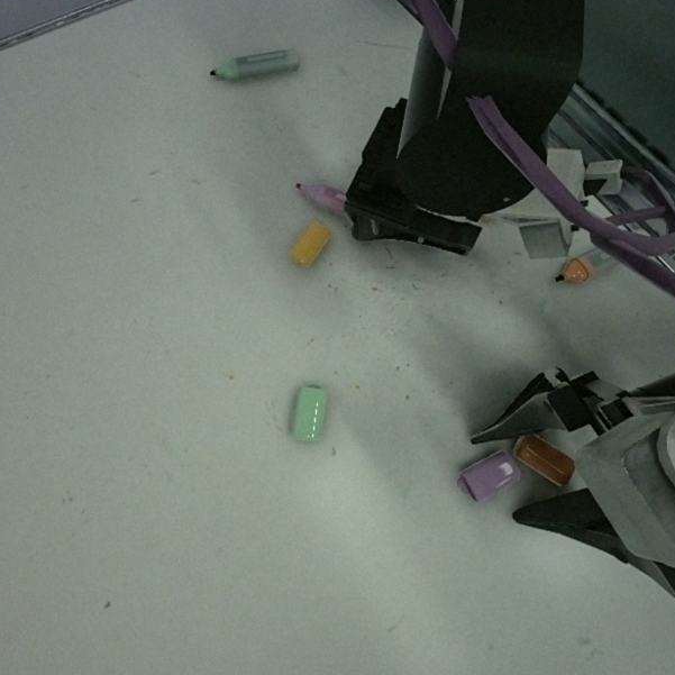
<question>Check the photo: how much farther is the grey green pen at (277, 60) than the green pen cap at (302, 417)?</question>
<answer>11.7 cm</answer>
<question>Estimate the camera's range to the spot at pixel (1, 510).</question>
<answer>27.5 cm</answer>
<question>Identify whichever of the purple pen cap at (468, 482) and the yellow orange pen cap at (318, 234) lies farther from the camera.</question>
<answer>The yellow orange pen cap</answer>
